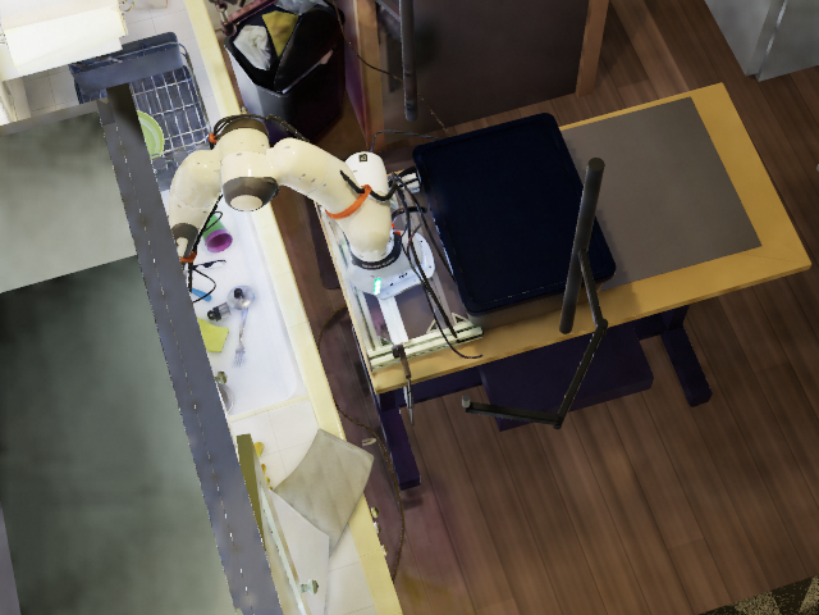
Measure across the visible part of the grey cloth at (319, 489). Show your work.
Actual size ≈ 18.5 cm
Edges: (289, 474), (355, 507)
Size in pixels = sqrt((355 - 289)^2 + (507 - 474)^2) = 74 px
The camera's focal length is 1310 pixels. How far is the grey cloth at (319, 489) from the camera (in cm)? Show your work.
Depth = focal length * actual size / size in pixels = 1310 * 18.5 / 74 = 327.5 cm
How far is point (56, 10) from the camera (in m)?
3.03
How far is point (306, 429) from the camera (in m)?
3.24
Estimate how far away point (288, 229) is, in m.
4.56
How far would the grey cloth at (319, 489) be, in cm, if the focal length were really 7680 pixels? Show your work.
Depth = focal length * actual size / size in pixels = 7680 * 18.5 / 74 = 1920.0 cm
